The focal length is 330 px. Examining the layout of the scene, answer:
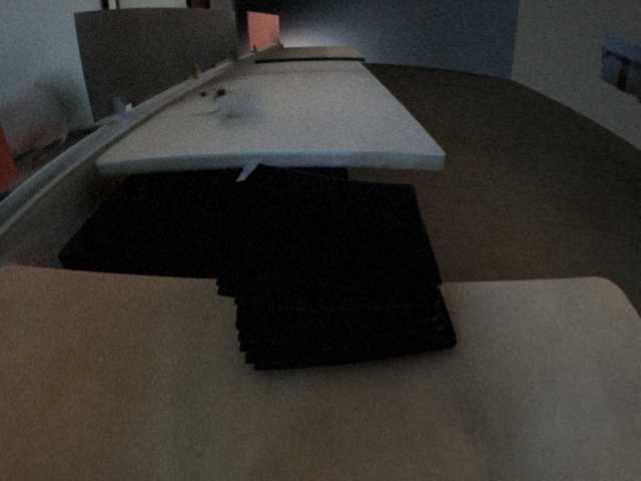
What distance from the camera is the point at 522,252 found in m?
1.512

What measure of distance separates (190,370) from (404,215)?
0.724 ft

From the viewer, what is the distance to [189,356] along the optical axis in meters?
0.263

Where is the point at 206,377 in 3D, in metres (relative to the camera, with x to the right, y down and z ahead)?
(-0.095, 0.114, 0.247)

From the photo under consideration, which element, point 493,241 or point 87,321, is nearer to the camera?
point 87,321

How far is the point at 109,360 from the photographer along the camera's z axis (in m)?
0.252

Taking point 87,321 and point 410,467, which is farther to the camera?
point 87,321

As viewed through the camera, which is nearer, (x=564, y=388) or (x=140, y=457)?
(x=140, y=457)

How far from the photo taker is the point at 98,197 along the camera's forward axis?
2.196 ft

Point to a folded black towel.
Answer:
[318, 213]

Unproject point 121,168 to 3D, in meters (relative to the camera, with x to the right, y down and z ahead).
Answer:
(-0.430, -0.155, 0.611)

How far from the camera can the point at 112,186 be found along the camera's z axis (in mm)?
725

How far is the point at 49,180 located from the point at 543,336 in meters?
0.840

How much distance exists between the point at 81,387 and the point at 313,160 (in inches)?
19.99

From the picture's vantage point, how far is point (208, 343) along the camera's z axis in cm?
27.6

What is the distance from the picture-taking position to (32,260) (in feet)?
1.498

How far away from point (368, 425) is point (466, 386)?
0.088 m

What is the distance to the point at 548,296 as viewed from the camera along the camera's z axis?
306 mm
